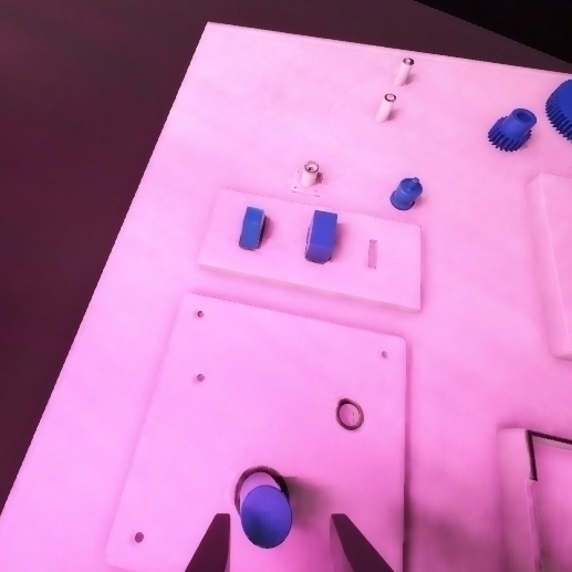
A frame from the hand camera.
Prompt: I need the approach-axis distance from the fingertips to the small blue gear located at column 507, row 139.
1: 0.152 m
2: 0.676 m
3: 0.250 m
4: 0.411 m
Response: 1

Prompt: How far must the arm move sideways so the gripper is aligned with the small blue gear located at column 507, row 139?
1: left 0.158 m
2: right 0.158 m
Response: 2

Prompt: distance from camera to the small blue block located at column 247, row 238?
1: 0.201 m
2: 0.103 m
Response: 1

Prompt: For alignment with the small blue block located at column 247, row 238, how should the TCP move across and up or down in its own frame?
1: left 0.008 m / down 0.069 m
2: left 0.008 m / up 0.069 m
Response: 2

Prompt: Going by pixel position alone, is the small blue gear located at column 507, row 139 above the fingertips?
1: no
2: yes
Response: 2

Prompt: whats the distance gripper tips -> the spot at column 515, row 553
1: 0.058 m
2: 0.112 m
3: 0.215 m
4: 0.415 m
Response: 2

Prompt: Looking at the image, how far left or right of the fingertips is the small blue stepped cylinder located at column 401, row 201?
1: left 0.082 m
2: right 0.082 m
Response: 2

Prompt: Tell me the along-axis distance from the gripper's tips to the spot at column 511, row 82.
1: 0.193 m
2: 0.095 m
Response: 1

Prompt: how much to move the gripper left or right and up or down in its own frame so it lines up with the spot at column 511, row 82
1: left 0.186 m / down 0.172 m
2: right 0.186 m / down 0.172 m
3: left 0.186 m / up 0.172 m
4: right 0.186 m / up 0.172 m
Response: 4

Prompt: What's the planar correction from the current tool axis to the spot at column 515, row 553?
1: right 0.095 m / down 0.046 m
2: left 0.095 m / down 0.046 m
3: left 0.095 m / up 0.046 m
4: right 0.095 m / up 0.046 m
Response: 1

